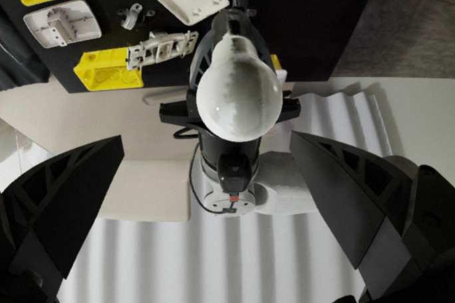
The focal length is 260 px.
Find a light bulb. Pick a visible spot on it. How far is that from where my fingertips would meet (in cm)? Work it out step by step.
Where the fingertips would meet: pixel (206, 154), depth ~ 12.6 cm
Light bulb: pixel (248, 84), depth ~ 15.2 cm
Forward = object depth - fingertip depth = 15.2 - 12.6 = 2.6 cm
Right of the fingertips ~ 2.4 cm
Down from the fingertips ~ -3.7 cm
Total distance = sqrt(forward**2 + right**2 + down**2) = sqrt(2.6**2 + 2.4**2 + (-3.7)**2) = 5.1 cm
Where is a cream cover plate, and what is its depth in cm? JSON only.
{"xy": [205, 2], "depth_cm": 33.9}
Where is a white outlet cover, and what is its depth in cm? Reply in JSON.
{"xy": [63, 15], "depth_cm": 33.0}
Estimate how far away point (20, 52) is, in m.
0.414
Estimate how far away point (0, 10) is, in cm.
32.4
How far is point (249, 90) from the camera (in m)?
0.151
